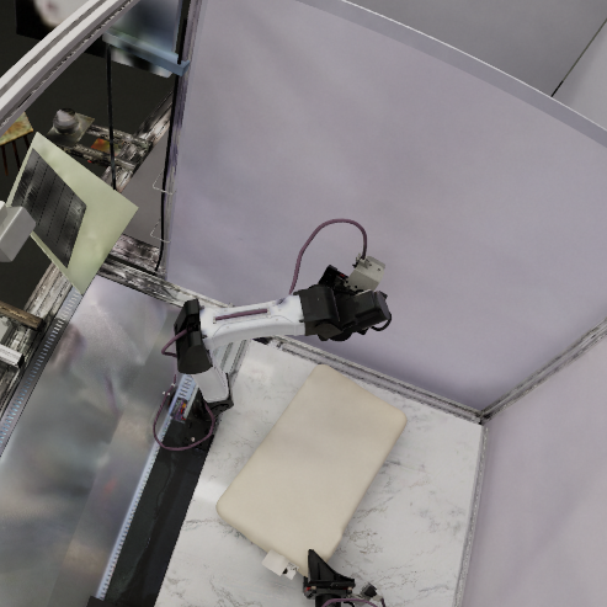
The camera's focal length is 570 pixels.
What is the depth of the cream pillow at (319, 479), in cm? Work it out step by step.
Actual span ≈ 27.0 cm
Opposite edges: (262, 441), (358, 505)
Span in the image = √((358 - 262)² + (505 - 441)²) = 115 px
Distance from the camera = focal length × actual span / span in the image = 570 × 27.0 / 115 = 133.8 cm
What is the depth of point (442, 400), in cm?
165.1
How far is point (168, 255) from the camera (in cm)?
146.4
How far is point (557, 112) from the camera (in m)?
0.84
